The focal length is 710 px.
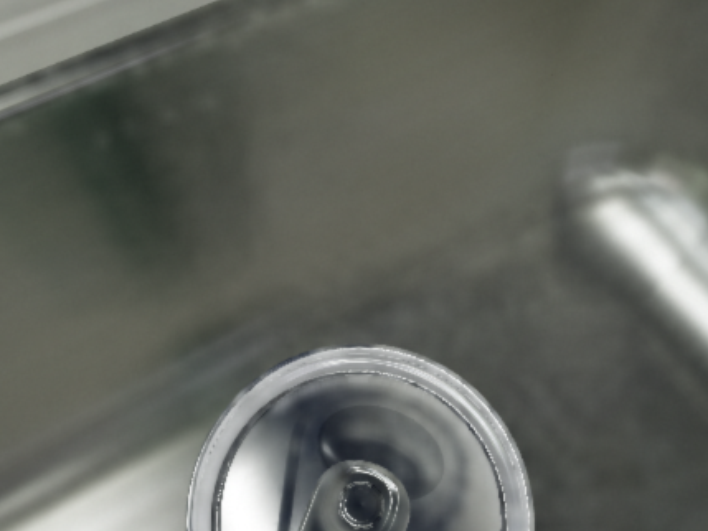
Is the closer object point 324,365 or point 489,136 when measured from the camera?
point 324,365

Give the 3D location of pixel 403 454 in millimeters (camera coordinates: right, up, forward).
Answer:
(8, -31, 115)

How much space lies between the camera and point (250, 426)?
120mm

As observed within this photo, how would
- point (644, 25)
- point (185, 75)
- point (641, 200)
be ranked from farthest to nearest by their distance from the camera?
point (641, 200) > point (644, 25) > point (185, 75)

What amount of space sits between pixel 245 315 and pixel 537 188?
0.352ft

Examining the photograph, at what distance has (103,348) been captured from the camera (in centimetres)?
18.6

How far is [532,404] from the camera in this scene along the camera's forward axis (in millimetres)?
224

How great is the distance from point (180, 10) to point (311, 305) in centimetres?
10.2

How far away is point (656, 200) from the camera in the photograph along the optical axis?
0.24 meters

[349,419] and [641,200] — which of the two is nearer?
[349,419]

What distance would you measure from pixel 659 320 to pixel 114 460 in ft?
0.58

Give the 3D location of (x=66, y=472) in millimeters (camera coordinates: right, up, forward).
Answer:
(-81, -58, 200)

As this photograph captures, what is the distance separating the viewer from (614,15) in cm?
19.9

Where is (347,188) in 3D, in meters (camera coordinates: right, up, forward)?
(-0.002, 0.021, 0.194)

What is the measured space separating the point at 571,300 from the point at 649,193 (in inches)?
1.77

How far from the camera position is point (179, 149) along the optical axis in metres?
0.15

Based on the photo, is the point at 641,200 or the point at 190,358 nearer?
the point at 190,358

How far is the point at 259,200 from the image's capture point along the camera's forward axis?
0.18m

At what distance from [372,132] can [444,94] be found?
0.02m

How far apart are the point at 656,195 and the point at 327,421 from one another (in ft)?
0.56

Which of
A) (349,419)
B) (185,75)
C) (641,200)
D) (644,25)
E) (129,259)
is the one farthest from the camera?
(641,200)

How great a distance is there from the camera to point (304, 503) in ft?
0.36

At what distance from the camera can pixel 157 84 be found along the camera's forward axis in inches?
5.50
